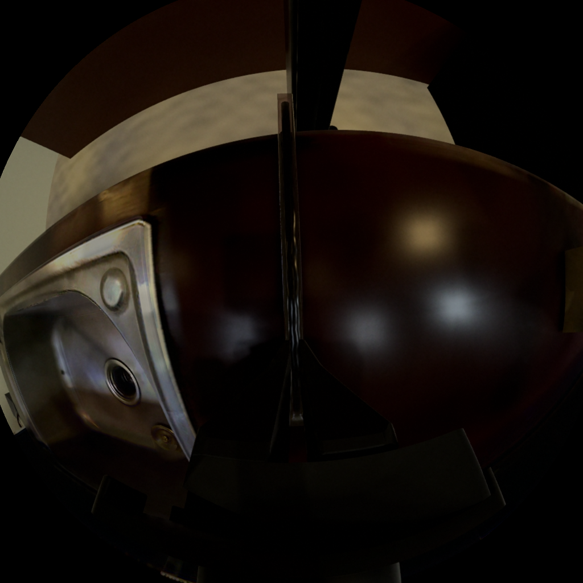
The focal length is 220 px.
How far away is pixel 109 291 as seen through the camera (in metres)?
0.121

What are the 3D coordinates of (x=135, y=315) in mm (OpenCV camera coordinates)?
(-107, 17, 121)

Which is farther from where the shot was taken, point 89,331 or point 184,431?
point 89,331

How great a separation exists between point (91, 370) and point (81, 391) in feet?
0.399

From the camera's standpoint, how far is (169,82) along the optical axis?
68.8 centimetres

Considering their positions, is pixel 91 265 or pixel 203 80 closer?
pixel 91 265

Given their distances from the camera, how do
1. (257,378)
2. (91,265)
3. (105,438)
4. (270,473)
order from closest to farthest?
(270,473)
(257,378)
(91,265)
(105,438)

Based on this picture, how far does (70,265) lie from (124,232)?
0.276 ft

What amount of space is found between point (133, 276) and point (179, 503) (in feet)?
1.245

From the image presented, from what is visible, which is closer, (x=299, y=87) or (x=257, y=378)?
(x=257, y=378)

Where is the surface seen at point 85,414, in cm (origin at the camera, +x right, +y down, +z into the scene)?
(-56.0, 33.4, 32.2)

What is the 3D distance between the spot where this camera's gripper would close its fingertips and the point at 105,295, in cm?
14.7

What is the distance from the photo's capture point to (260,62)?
716 mm

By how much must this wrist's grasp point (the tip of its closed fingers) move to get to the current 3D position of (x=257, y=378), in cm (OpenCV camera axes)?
(-1.4, -0.1, -4.6)

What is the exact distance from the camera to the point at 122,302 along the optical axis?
12.2cm

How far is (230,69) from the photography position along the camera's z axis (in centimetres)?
73.3

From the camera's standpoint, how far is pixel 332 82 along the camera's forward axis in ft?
0.891

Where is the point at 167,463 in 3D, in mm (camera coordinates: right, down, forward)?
(-251, 348, 287)

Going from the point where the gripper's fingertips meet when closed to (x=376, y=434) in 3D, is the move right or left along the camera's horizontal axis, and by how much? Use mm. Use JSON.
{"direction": "right", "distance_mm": 18}

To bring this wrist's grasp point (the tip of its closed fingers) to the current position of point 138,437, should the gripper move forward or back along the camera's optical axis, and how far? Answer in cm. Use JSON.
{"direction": "forward", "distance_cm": 21.0}

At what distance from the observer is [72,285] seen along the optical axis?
125mm

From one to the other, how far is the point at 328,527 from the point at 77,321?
1.857ft

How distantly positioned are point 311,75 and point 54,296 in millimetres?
530

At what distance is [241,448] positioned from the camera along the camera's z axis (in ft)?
0.126

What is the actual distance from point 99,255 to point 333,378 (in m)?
0.184

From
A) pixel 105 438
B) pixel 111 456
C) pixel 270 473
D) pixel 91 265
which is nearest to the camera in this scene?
pixel 270 473

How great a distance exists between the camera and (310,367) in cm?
7.9
